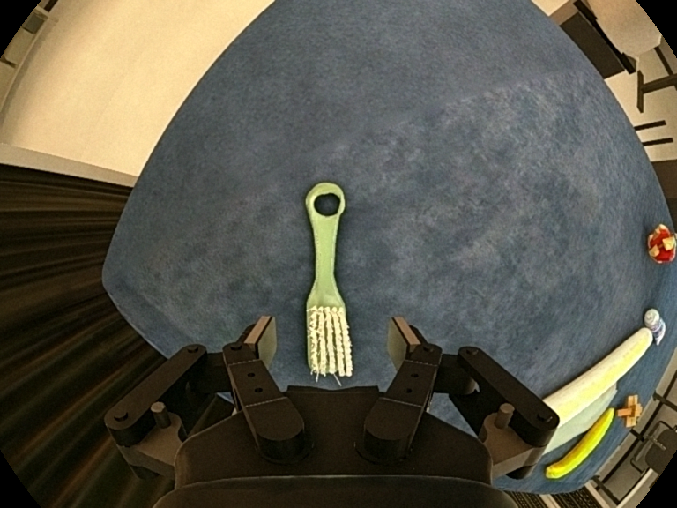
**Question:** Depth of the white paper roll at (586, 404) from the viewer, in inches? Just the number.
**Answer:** 8.3

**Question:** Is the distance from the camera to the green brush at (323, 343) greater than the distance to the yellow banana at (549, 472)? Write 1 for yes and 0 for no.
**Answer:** 0

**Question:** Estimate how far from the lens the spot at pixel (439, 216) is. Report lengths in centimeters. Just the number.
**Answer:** 21.5

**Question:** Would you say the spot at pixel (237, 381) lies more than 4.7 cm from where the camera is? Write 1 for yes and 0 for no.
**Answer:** 1

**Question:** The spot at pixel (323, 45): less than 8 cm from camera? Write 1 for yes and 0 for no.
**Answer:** 0

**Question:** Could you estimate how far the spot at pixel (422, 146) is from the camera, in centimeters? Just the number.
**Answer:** 20.6

